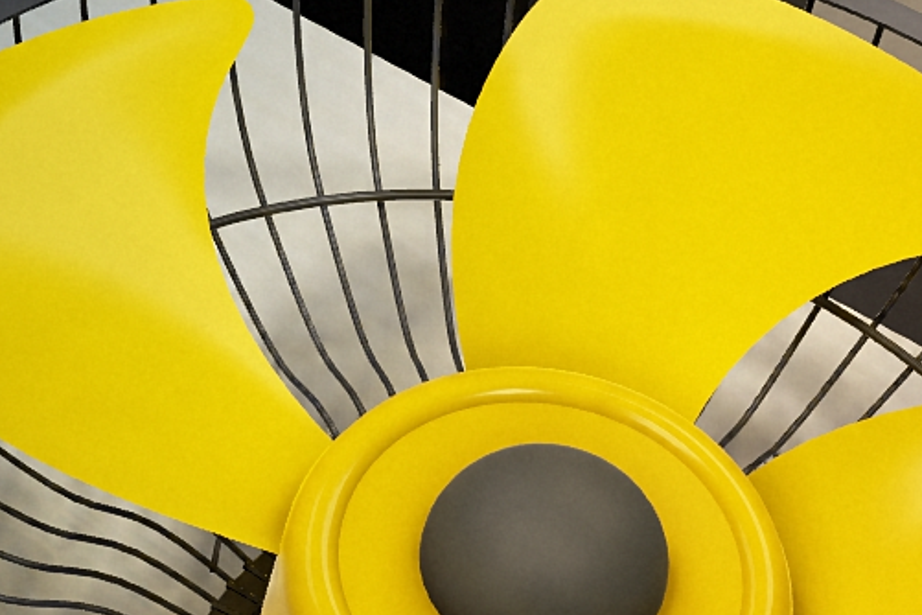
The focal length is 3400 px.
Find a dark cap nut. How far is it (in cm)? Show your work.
Location: (560, 566)
Edge pixels: (419, 556), (668, 556)
Size in pixels = 668 - 419 = 249 px
Physical size ≈ 3.6 cm
Distance from the camera = focal length · physical size / size in pixels = 3400 · 3.6 / 249 = 49.2 cm
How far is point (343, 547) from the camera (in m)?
0.498
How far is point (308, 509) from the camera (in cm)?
50.0
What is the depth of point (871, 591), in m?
0.525
